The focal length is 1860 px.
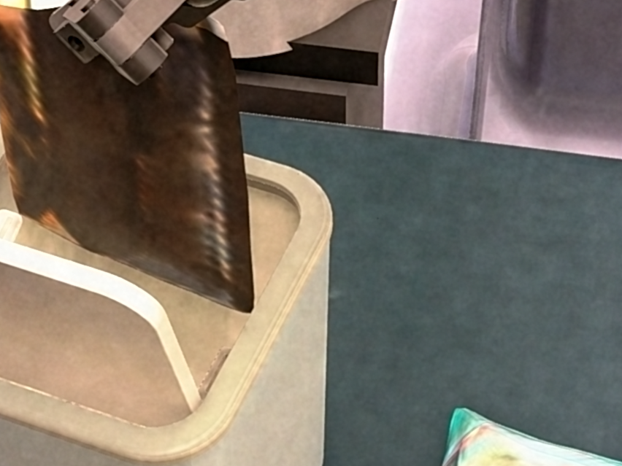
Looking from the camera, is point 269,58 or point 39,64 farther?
point 269,58

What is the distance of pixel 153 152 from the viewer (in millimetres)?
620

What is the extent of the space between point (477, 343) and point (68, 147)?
277mm

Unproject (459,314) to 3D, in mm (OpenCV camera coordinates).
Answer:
(69, 38, 865)

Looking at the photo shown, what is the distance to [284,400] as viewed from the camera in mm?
697

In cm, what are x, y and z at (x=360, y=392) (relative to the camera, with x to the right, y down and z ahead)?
(2.2, 7.2, 83.7)

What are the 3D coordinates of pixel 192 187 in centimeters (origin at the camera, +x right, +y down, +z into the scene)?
(-4.0, -1.6, 62.8)

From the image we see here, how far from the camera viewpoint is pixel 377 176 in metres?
0.923

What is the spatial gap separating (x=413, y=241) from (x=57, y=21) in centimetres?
33.0

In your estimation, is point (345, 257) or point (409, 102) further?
point (409, 102)

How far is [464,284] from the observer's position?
0.877 m

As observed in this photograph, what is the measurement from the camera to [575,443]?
2.682ft

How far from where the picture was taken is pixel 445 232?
898mm

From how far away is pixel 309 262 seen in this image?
671mm

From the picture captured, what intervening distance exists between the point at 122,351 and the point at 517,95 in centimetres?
60.0

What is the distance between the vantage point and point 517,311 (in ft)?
2.842

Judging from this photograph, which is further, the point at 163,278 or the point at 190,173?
the point at 163,278

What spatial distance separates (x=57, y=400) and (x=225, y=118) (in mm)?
116

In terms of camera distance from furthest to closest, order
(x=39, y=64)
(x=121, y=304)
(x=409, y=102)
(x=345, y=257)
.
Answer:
(x=409, y=102) > (x=345, y=257) > (x=39, y=64) > (x=121, y=304)

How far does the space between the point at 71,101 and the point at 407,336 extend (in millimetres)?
282

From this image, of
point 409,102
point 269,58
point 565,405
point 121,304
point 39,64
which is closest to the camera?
point 121,304

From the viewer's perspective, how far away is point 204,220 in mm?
641

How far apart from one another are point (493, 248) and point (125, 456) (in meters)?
0.318
